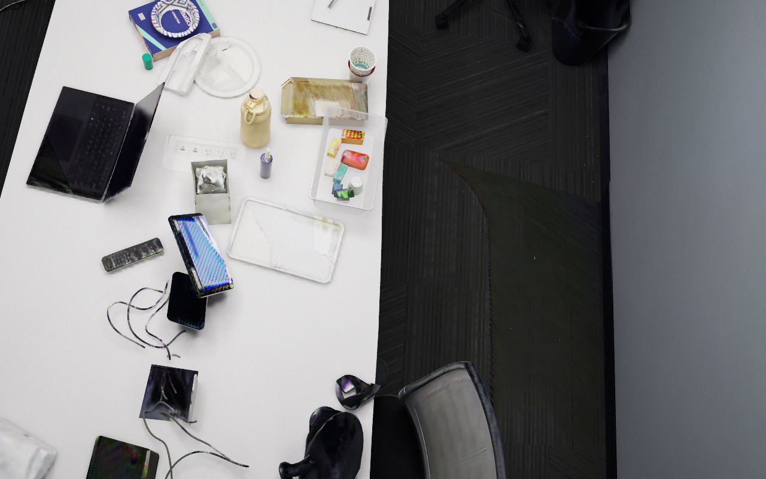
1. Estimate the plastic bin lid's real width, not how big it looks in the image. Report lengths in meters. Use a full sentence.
The span of the plastic bin lid from edge to edge is 0.21 m.
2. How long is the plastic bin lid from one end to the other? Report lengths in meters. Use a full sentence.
The longest visible dimension of the plastic bin lid is 0.33 m.
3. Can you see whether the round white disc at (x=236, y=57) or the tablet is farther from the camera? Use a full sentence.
Of the round white disc at (x=236, y=57) and the tablet, the one with the larger depth is the round white disc.
